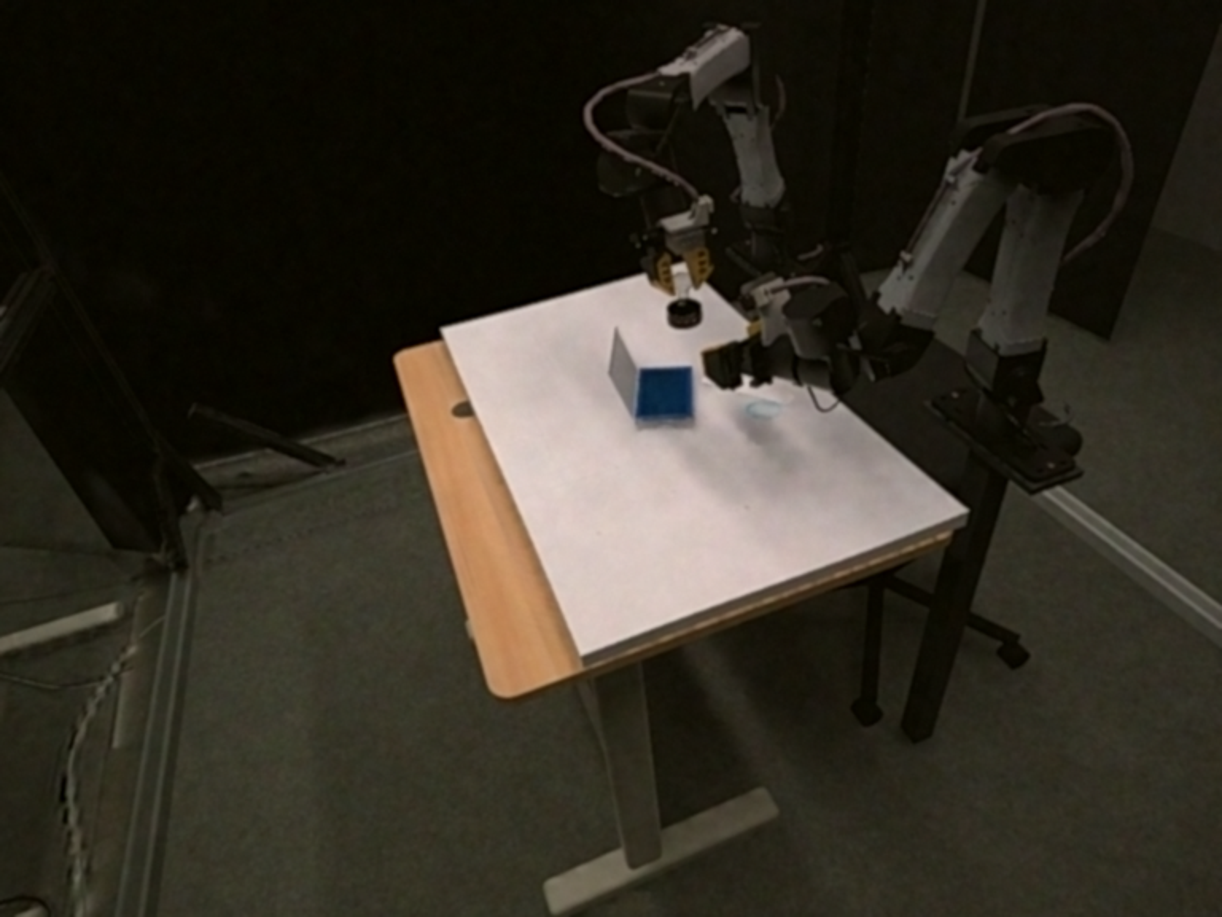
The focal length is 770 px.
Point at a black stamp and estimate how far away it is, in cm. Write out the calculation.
Pixel: (681, 311)
Opposite edges: (684, 272), (684, 323)
Span in the image = 323 - 272 = 51 px
Physical span ~ 7.1 cm
Depth = focal length * physical span / span in the image = 770 * 7.1 / 51 = 107.2 cm
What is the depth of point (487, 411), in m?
1.192
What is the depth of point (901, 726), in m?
1.484
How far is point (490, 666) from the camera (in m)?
0.838
